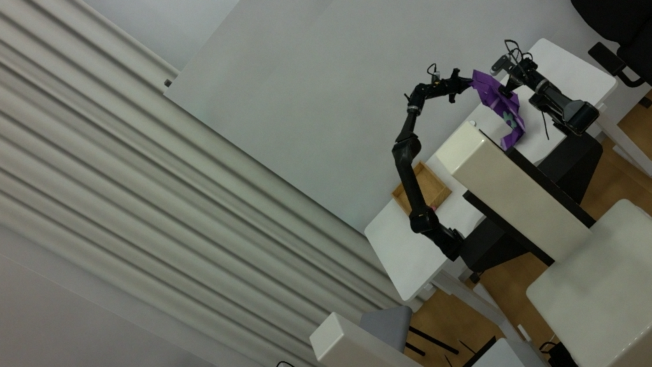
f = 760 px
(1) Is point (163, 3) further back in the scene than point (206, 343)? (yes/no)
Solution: No.
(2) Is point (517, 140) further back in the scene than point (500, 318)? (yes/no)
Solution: No.
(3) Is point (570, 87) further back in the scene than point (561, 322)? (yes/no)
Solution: Yes.
